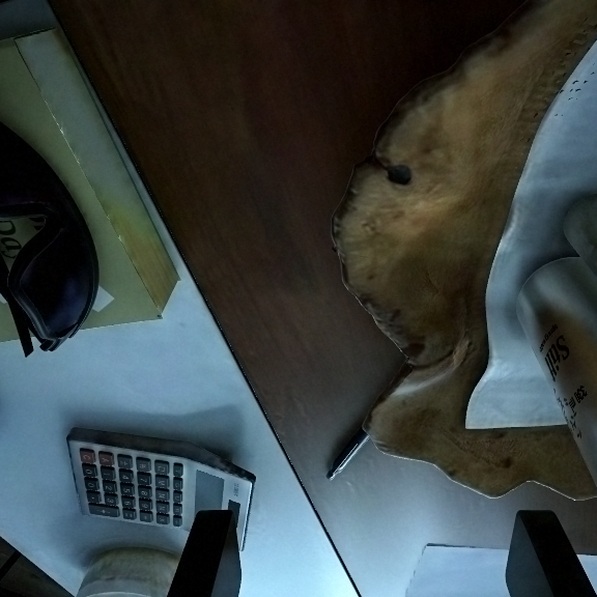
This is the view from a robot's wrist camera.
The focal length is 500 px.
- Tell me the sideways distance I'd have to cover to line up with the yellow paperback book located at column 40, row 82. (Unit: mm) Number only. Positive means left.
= 129
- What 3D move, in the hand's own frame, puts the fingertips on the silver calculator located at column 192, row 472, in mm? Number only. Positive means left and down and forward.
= 120, 184, 213
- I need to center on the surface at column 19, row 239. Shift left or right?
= left
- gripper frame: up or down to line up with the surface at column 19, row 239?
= up
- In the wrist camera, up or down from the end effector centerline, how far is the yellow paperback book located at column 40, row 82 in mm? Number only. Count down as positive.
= -88
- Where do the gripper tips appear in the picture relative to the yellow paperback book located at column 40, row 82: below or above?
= below
